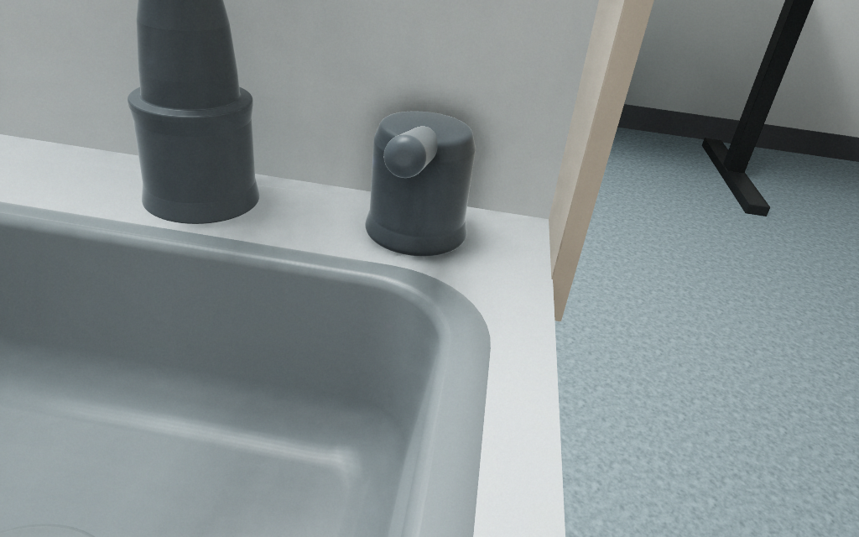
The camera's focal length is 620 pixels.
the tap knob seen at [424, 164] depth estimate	17.2cm
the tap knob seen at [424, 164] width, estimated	3.5cm
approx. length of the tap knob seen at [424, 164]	5.1cm
